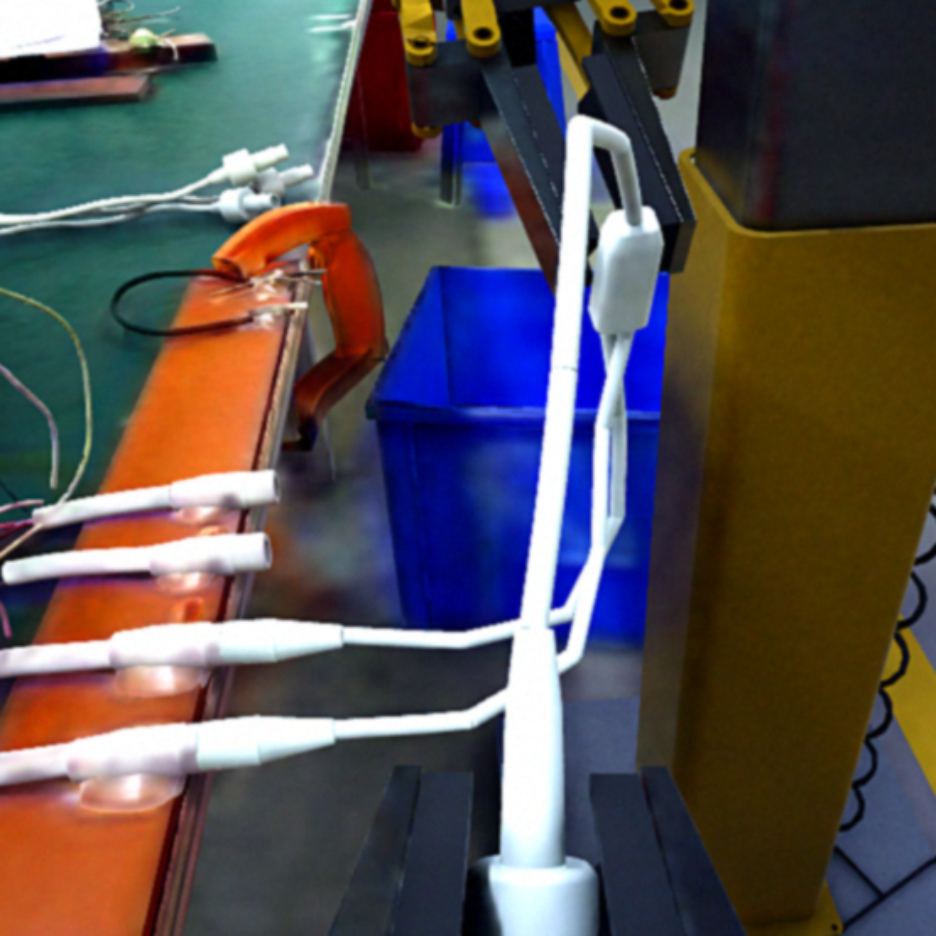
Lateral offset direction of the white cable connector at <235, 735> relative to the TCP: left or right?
left

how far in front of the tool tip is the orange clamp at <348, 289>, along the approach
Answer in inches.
16.6 in

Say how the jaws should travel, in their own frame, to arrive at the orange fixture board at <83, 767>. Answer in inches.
left by 4.3 in, down by 1.3 in, forward by 3.5 in

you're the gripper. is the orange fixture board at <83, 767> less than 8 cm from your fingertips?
no

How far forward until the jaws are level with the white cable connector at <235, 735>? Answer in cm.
9.3 cm

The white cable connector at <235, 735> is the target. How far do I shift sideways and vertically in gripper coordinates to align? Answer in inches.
left by 2.9 in, down by 1.1 in

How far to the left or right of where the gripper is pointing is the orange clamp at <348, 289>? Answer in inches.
left by 3.8 in

